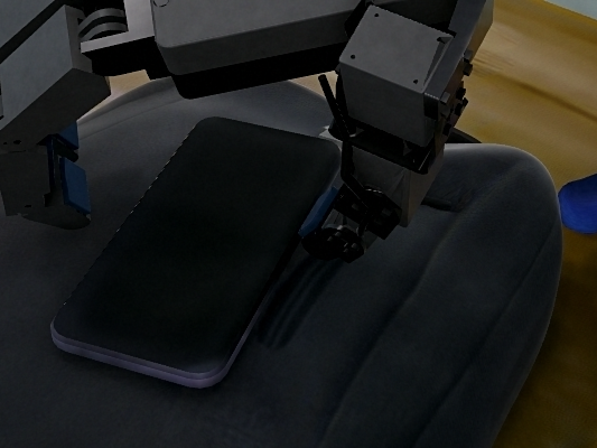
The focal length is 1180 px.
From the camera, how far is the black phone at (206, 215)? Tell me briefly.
Roughly 52.2 cm from the viewpoint.
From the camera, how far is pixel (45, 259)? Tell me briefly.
Roughly 51.6 cm from the viewpoint.
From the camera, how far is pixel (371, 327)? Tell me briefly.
Roughly 51.0 cm from the viewpoint.
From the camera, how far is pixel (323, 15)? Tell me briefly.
Roughly 39.0 cm from the viewpoint.
